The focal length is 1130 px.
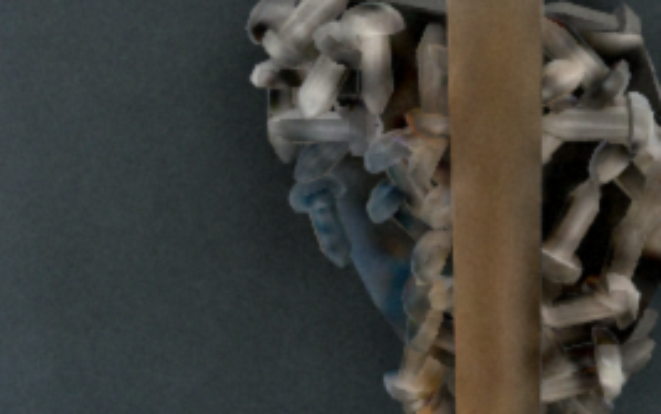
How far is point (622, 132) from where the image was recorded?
6.8 cm

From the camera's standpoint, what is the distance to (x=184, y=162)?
0.08m

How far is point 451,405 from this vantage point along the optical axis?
0.267 ft

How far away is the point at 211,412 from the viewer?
0.09 m

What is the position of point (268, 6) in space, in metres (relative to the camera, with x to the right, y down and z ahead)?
(-0.004, -0.012, 0.072)

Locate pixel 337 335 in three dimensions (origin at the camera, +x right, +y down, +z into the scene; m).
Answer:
(0.001, 0.010, 0.087)

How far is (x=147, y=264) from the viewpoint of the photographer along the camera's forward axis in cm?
8.7

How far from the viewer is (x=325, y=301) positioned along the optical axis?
87mm

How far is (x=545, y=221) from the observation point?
0.07m

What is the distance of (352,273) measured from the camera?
0.09 m
